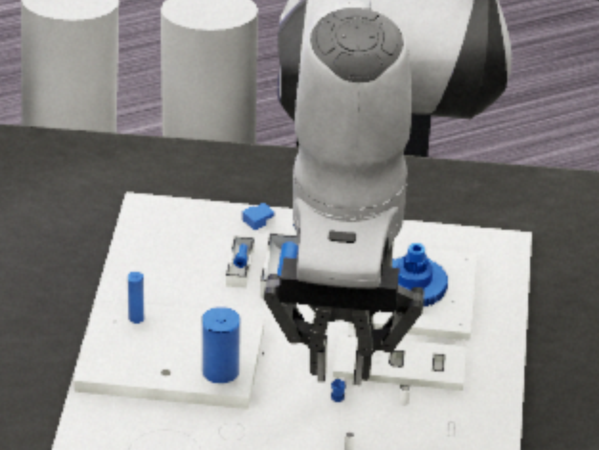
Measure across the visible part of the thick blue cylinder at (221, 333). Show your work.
Real span ≈ 6.6 cm
Edge pixels: (221, 306), (221, 382)
Span in pixels = 382 − 306 = 76 px
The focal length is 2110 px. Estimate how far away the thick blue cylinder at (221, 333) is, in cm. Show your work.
Depth = focal length × real span ÷ span in pixels = 2110 × 6.6 ÷ 76 = 183.2 cm
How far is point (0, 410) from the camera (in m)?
1.767
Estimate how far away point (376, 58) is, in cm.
154.0
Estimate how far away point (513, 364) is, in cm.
184.2
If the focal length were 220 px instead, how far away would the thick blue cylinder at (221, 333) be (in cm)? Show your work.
Depth = focal length × real span ÷ span in pixels = 220 × 6.6 ÷ 76 = 19.1 cm
